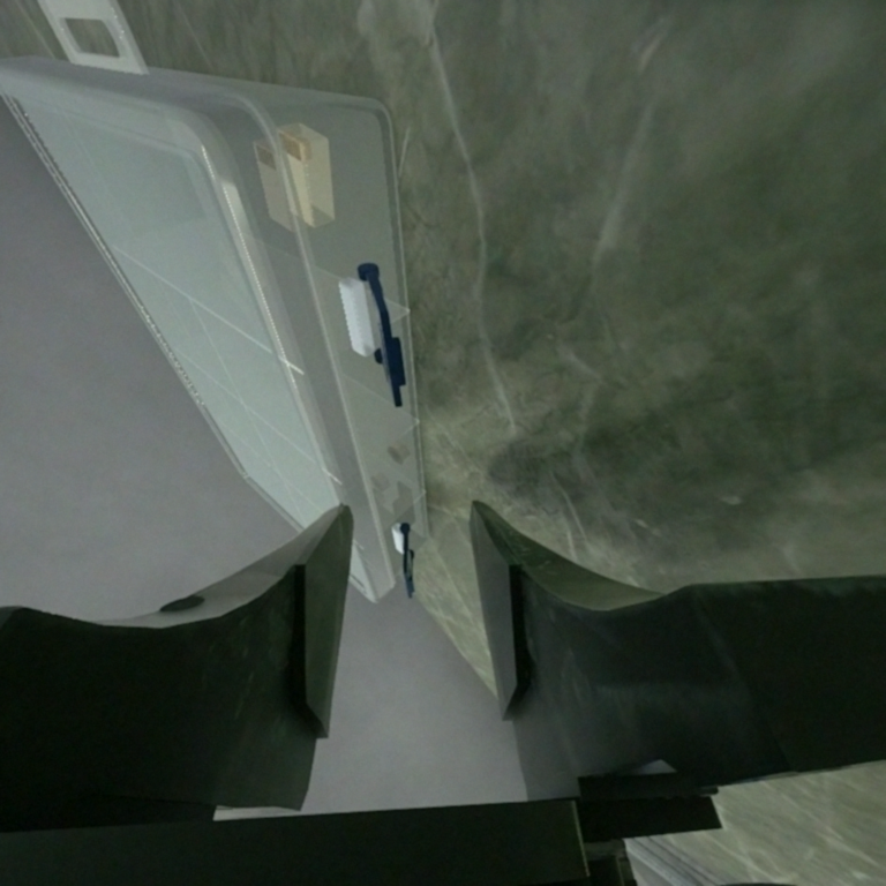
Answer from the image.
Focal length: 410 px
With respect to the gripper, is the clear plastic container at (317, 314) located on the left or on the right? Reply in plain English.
With the gripper as reference, the clear plastic container sits to the left.
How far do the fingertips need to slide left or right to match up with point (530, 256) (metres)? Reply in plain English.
I need to move sideways to line up with point (530, 256), and the move is 0.031 meters to the right.
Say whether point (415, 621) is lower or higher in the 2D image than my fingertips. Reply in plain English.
Point (415, 621) is lower in the 2D image.
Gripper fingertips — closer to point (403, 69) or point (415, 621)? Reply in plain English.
When point (403, 69) and point (415, 621) are compared by distance to the fingertips, the closer is point (403, 69).
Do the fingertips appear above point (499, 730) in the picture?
Yes.
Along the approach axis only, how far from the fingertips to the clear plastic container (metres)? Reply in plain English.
Ignoring sideways offset, the clear plastic container is ahead of the fingertips along the approach axis by 0.007 meters.
